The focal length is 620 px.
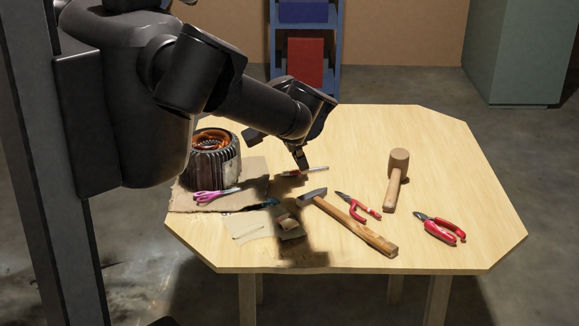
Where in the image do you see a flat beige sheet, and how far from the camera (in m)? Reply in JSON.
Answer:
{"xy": [257, 216], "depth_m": 1.598}

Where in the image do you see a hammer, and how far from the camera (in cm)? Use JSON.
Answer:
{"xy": [370, 234], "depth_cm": 150.2}

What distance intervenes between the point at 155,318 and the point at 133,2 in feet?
4.984

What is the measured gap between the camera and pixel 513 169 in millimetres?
3337

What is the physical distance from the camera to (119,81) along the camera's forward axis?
1074 millimetres

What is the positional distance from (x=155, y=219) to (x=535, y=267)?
1.698 m

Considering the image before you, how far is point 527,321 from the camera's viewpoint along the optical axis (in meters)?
2.365

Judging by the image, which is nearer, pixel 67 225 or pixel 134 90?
pixel 134 90

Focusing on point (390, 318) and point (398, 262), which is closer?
point (398, 262)

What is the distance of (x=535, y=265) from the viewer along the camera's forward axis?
104.29 inches

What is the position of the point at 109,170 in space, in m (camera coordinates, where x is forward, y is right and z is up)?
(1.167, -0.339, -0.013)

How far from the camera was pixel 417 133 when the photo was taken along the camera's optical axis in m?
2.024

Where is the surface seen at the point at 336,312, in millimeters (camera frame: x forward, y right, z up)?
(2386, 182, -577)

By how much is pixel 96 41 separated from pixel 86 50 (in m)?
0.023

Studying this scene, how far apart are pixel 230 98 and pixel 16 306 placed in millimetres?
1767

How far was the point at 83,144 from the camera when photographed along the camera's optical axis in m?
1.109

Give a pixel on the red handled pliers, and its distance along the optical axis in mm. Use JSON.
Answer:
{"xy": [462, 235], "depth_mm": 1503}

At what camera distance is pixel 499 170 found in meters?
3.324

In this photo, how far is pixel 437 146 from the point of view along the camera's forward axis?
1947 mm

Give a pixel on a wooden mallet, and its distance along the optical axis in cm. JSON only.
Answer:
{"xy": [396, 158], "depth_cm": 170.7}

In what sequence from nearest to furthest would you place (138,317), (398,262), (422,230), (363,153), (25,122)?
(25,122) → (398,262) → (422,230) → (363,153) → (138,317)
